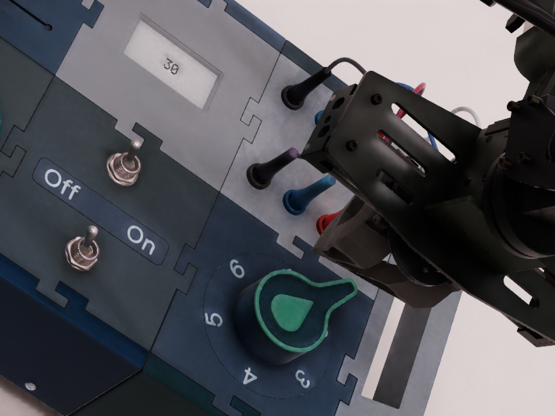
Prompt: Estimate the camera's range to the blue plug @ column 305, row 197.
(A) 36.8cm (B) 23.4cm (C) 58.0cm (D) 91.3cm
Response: (D)

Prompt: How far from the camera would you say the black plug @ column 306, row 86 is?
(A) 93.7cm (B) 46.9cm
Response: (A)

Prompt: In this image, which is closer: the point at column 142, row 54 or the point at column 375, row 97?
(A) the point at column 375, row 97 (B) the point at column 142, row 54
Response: (A)

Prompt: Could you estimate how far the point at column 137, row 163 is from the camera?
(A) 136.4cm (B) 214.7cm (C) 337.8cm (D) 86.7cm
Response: (D)

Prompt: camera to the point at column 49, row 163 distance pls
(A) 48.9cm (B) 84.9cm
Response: (B)

